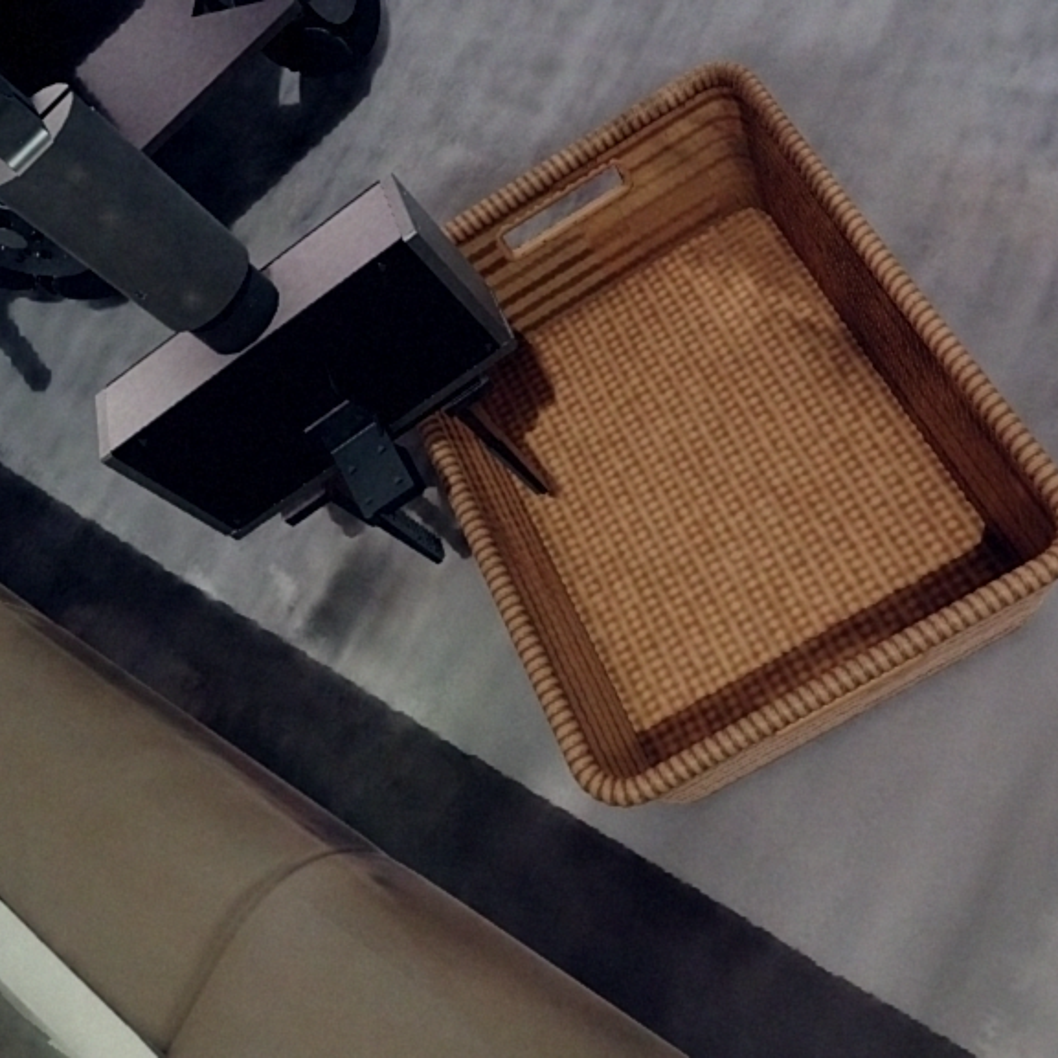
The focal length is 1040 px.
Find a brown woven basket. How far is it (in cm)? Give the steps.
Location: (693, 599)
Edge pixels: (533, 169), (871, 708)
Span in pixels = sqrt((871 - 533)**2 + (708 - 169)**2) = 636 px
Physical span ~ 34.4 cm
Depth = focal length * physical span / span in pixels = 1040 * 34.4 / 636 = 56.3 cm
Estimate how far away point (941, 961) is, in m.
0.51
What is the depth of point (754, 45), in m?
0.72
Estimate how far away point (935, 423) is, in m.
0.55
